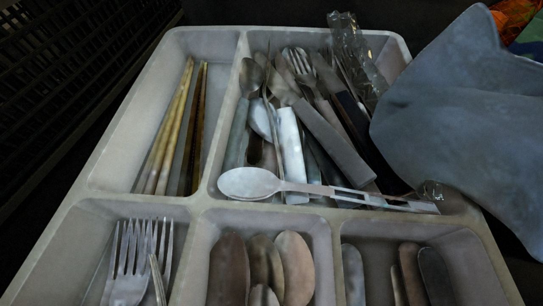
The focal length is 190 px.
When you look at this picture and think about how far things are from the camera, which would you say is nearer, the transparent plastic packet at x=356, y=71 or the fork at x=131, y=293? Answer: fork
When you look at this picture and think about how far things are from the camera, which would you say is nearer, pixel x=113, y=193 or the chopstick at x=162, y=179? Answer: pixel x=113, y=193
When you look at this picture and think about how far things are from the camera, which would you say is nearer, pixel x=481, y=118 or pixel x=314, y=35? Answer: pixel x=481, y=118
When you look at this picture and think about how far things are from the camera, which would you say is nearer, the grey knife at x=323, y=128 or the spoon at x=231, y=256? Answer: spoon
When you look at this picture and think about how far things are from the camera, which would you say is nearer, pixel x=499, y=41 or pixel x=287, y=24? Answer: pixel x=499, y=41
When you look at this picture and think about how far things are from the camera, which would you say is nearer, pixel x=104, y=88 or pixel x=210, y=14? Answer: pixel x=104, y=88
